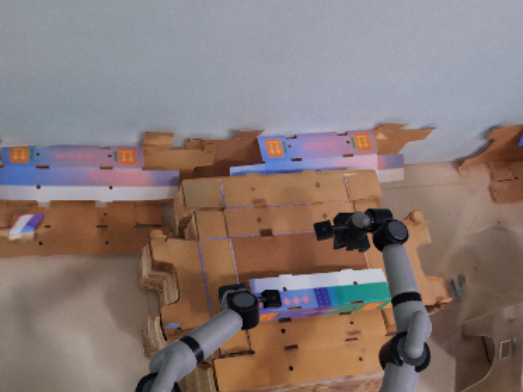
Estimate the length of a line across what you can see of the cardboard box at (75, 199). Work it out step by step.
Physical size ≈ 33.8 cm
Endpoints: (69, 144), (81, 253)
Size in the image = sqrt((81 - 69)^2 + (253 - 144)^2) = 110 px
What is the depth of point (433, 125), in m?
2.138
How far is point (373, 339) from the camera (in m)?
1.774
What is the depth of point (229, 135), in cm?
196.7
